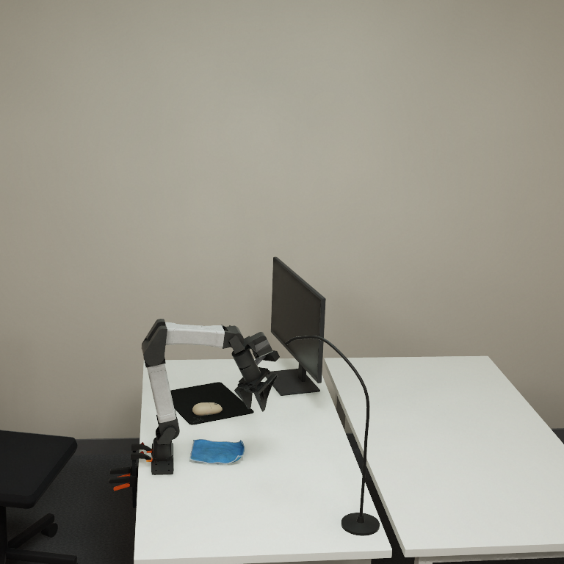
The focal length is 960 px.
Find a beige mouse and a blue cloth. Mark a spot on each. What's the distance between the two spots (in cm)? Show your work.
Beige mouse: at (205, 407), depth ≈ 338.3 cm
Blue cloth: at (222, 448), depth ≈ 315.1 cm
Gap across the image ≈ 13.0 cm
Depth gap = 338.3 − 315.1 = 23.2 cm
Straight-line distance = √(gap across the image² + depth gap²) = √(13.0² + 23.2²) = 26.6 cm
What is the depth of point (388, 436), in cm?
328.3
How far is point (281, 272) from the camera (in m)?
3.72
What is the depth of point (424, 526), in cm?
274.5
